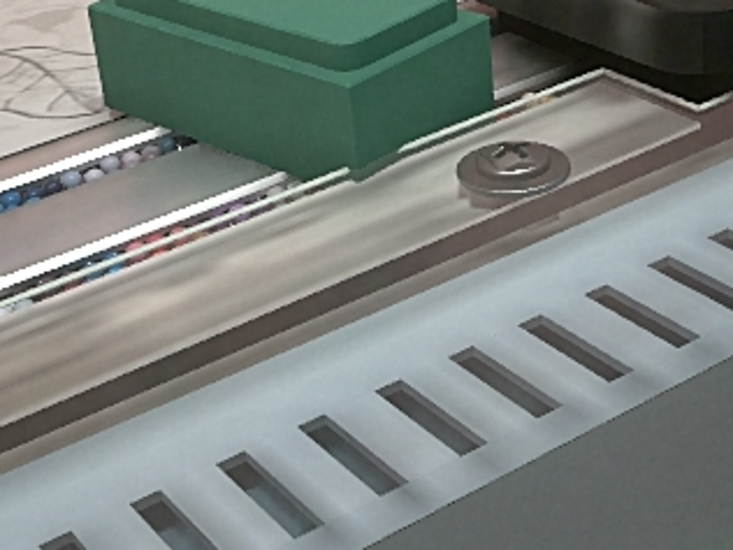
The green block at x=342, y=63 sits 22.9 cm from the camera.
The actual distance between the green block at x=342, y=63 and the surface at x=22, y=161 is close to 6.3 cm.
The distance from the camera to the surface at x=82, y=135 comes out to 26.7 cm.
